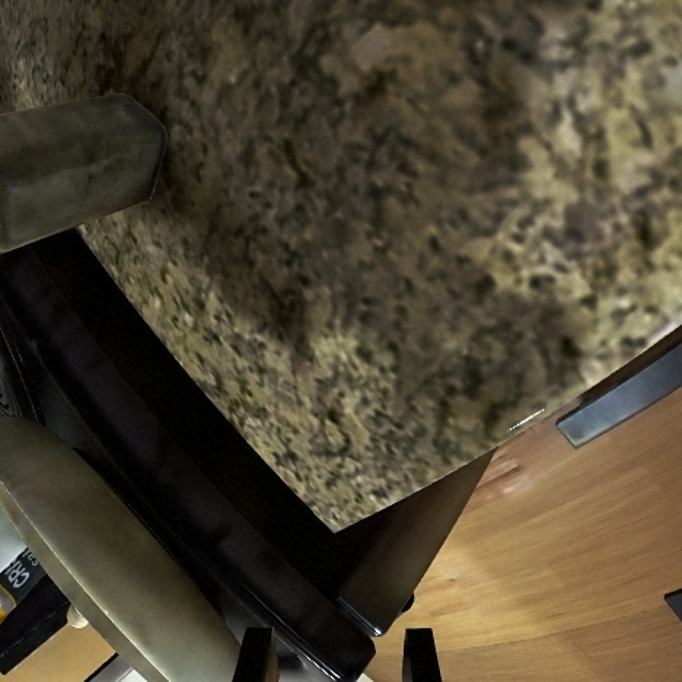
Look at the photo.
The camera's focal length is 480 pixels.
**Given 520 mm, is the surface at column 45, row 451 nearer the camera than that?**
yes

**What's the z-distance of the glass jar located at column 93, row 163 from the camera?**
I'd say 175 mm.

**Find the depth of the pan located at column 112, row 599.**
Maybe 179 mm.

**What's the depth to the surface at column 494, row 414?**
Roughly 171 mm.

